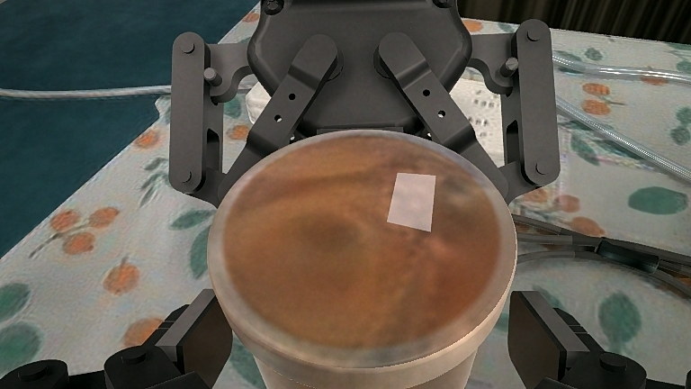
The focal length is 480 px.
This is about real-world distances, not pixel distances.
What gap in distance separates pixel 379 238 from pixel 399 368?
35mm

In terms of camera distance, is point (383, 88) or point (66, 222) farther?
point (66, 222)

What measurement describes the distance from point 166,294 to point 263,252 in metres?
0.211

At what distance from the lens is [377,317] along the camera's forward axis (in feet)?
0.355

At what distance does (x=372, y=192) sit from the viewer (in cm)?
13.6

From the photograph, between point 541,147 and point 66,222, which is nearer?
point 541,147

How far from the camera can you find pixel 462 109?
37.8 cm

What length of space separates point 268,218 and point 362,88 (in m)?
0.065

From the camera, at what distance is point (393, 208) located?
0.131 m

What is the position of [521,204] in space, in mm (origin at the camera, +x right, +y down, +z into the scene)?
(128, 8, 345)

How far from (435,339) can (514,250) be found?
0.108 ft

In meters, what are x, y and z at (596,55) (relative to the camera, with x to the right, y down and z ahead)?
(0.251, -0.139, 0.475)

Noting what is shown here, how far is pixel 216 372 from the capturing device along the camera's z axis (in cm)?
13.4

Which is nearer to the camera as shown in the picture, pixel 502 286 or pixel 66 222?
pixel 502 286

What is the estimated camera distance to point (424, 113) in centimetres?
16.3

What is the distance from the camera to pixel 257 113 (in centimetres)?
40.2

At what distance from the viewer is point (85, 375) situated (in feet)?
0.348

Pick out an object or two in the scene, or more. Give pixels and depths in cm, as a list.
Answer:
- thin translucent tubing (646, 153): 36.3 cm
